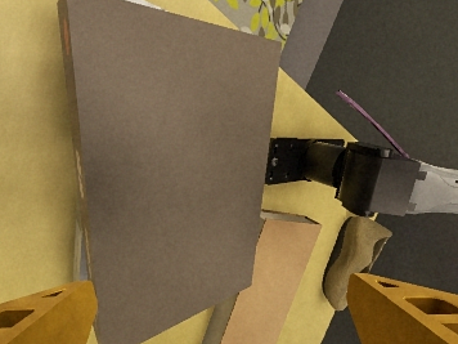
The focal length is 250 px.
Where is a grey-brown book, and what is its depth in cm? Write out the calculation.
Position in the image: (161, 235)
Edges: (76, 174), (267, 153)
Size in the image = √((267 − 76)² + (174 − 153)²) = 192 px
Actual size ≈ 16.5 cm
Depth = focal length × actual size ÷ size in the image = 250 × 16.5 ÷ 192 = 21.5 cm
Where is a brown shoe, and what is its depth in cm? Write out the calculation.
Position in the image: (351, 255)
Edges: (326, 298), (372, 220)
Size in the image = √((372 − 326)² + (298 − 220)²) = 91 px
Actual size ≈ 21.5 cm
Depth = focal length × actual size ÷ size in the image = 250 × 21.5 ÷ 91 = 59.1 cm
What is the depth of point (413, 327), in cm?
6.2
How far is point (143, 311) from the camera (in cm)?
21.5
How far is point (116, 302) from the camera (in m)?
0.197
